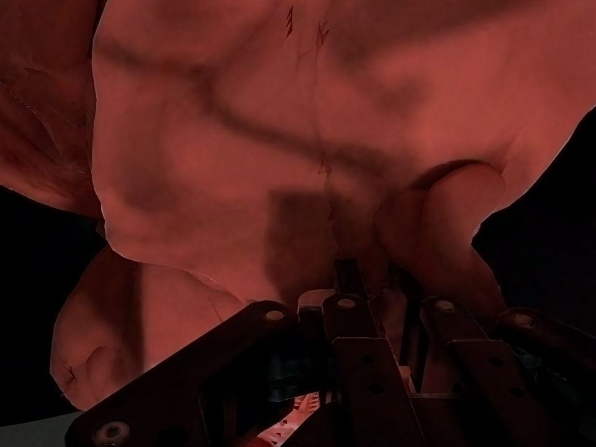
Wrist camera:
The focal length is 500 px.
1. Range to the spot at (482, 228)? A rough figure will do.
35 centimetres
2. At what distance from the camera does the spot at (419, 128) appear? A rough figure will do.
15 centimetres
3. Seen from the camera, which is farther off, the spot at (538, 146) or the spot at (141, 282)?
the spot at (141, 282)
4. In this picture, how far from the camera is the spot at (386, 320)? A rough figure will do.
16 centimetres
